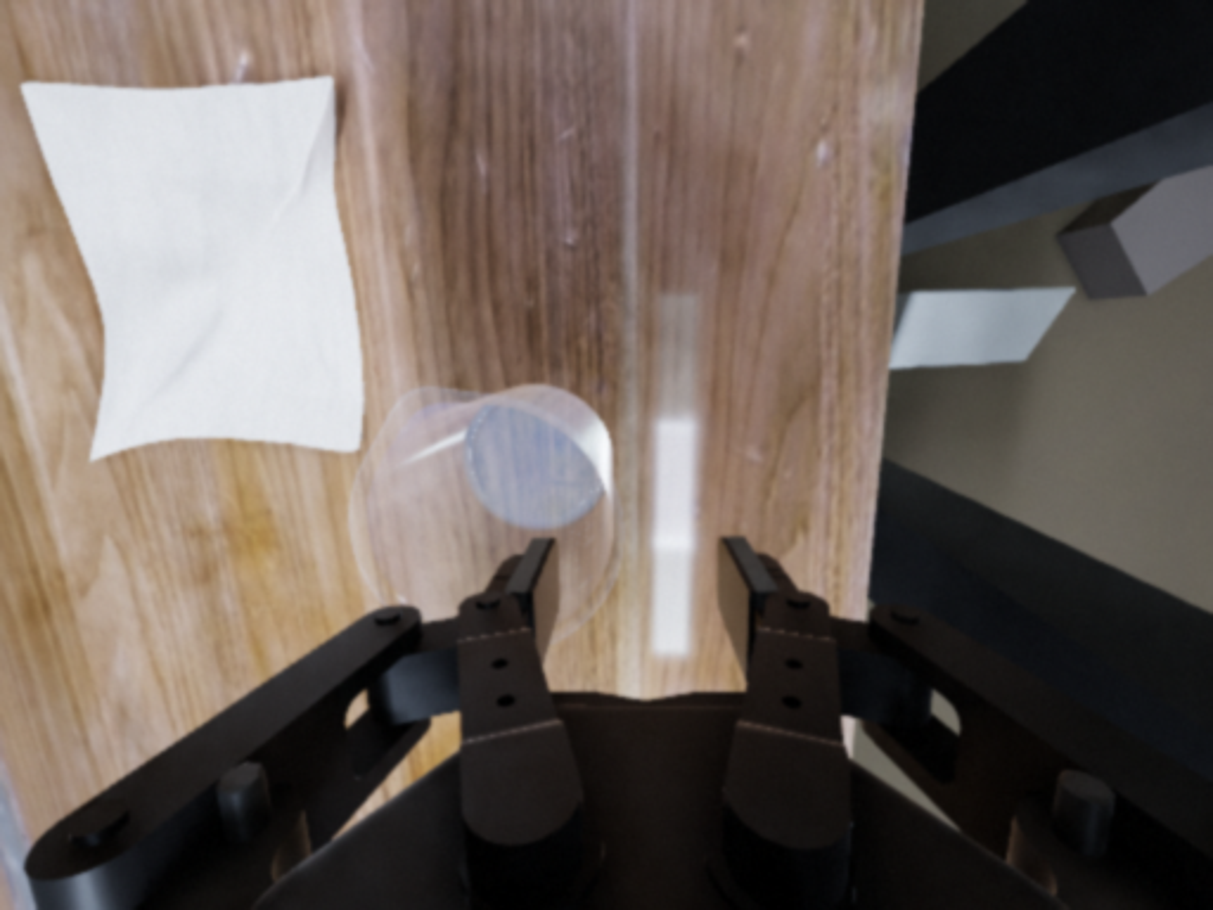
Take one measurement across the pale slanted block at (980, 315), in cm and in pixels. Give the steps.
True size: about 10.5 cm
Edges: (979, 289), (983, 364)
Size in pixels = sqrt((983 - 979)^2 + (364 - 289)^2) = 75 px
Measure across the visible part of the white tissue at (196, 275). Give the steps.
True size: about 14.3 cm
Edges: (178, 90), (213, 437)
Size in pixels = sqrt((213 - 178)^2 + (437 - 90)^2) = 349 px
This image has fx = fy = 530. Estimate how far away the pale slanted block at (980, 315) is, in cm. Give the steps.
Depth = focal length * true size / size in pixels = 530 * 10.5 / 75 = 74.2 cm
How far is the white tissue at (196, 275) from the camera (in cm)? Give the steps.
Depth = focal length * true size / size in pixels = 530 * 14.3 / 349 = 21.7 cm
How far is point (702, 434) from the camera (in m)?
0.238
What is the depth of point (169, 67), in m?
0.214
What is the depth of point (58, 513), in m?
0.258
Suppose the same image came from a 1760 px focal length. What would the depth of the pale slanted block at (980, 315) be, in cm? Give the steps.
Depth = focal length * true size / size in pixels = 1760 * 10.5 / 75 = 246.4 cm
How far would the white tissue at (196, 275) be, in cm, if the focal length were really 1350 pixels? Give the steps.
Depth = focal length * true size / size in pixels = 1350 * 14.3 / 349 = 55.3 cm
